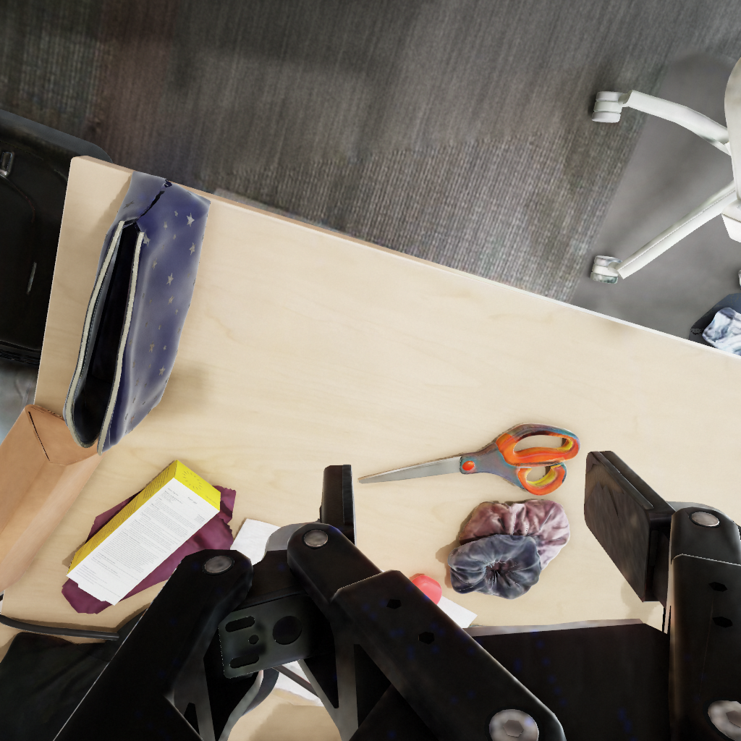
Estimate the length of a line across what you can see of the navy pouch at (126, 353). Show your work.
Physical span ≈ 18.5 cm
Endpoints: (103, 452), (168, 181)
Apparent span = √((168 - 103)² + (452 - 181)²) = 279 px
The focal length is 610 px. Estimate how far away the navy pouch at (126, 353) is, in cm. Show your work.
Depth = focal length × physical span / apparent span = 610 × 18.5 / 279 = 40.4 cm
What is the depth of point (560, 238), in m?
1.322
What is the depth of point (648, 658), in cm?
9.0
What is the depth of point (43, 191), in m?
0.922
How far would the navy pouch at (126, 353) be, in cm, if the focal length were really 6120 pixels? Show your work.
Depth = focal length × physical span / apparent span = 6120 × 18.5 / 279 = 405.8 cm
